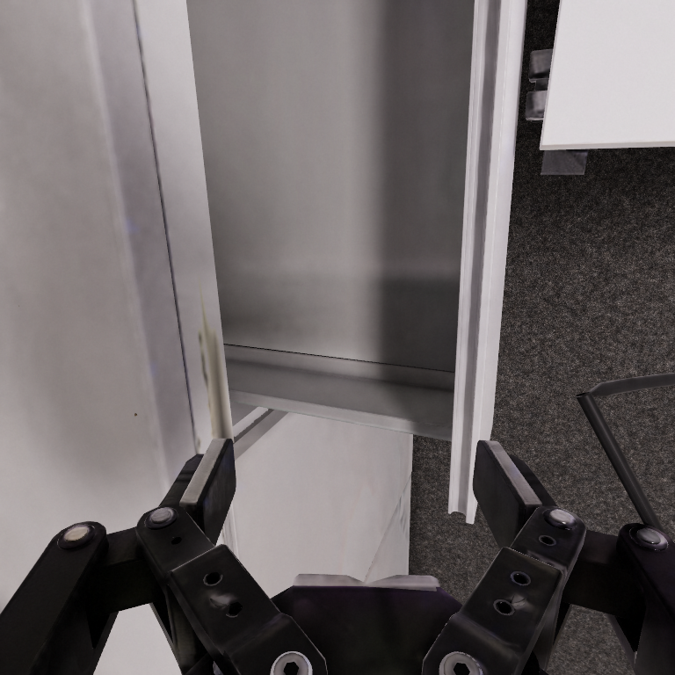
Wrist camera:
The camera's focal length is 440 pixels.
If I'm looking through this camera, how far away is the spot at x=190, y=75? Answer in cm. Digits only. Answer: 32.1
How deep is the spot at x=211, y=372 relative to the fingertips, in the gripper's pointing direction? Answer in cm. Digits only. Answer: 20.0
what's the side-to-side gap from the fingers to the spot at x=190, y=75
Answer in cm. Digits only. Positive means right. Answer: -11.3
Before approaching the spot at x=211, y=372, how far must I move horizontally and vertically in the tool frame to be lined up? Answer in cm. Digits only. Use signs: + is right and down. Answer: (-11.3, 5.0)
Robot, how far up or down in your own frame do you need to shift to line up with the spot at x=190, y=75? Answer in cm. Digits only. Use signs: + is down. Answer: -17.6
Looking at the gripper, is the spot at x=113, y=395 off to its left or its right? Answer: left
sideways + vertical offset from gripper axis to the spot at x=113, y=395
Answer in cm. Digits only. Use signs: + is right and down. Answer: (-15.6, 3.6)
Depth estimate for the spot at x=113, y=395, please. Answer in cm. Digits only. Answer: 29.7
